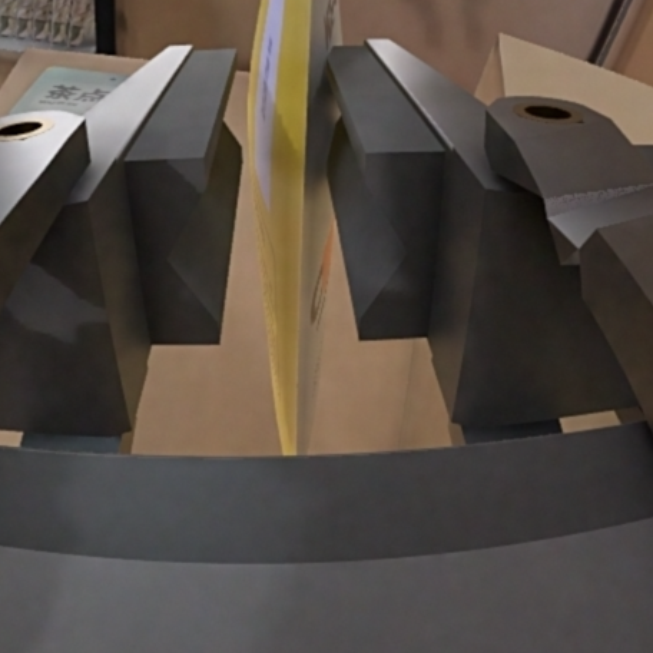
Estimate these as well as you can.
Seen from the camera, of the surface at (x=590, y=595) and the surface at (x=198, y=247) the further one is the surface at (x=198, y=247).
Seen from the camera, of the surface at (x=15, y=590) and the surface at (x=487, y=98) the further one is the surface at (x=487, y=98).
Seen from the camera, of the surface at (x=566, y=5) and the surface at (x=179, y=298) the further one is the surface at (x=566, y=5).
